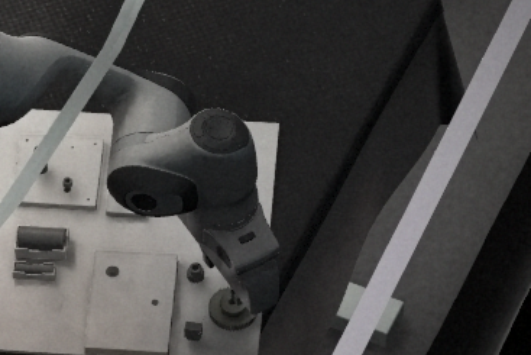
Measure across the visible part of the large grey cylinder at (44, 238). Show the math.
Physical span ≈ 6.0 cm
Opposite edges: (17, 238), (64, 238)
Apparent span = 64 - 17 = 47 px
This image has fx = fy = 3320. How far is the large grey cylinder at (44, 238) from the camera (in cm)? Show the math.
Distance from the camera = focal length * physical span / apparent span = 3320 * 6.0 / 47 = 423.8 cm
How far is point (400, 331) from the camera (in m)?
5.135
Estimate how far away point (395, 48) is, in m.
4.418
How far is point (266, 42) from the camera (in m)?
4.433
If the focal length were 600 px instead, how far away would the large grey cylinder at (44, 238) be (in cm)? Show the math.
Distance from the camera = focal length * physical span / apparent span = 600 * 6.0 / 47 = 76.6 cm
